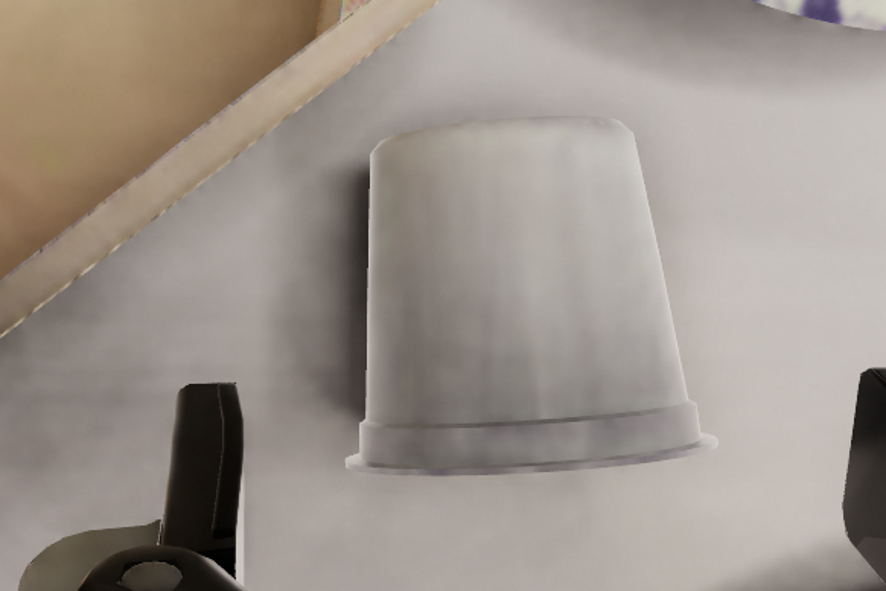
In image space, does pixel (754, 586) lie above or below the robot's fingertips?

Below.

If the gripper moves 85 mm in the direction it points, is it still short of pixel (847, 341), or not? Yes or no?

No.

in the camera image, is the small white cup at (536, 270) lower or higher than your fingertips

Higher.

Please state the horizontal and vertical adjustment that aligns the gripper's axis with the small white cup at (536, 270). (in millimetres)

3 mm right and 14 mm up.

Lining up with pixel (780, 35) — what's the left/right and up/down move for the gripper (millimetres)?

52 mm right and 34 mm up.

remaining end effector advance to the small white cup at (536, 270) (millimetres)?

14 mm.

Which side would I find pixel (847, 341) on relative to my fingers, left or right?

Right.

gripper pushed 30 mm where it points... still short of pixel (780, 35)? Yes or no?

Yes.

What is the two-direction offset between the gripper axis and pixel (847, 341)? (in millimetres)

62 mm right and 13 mm down.

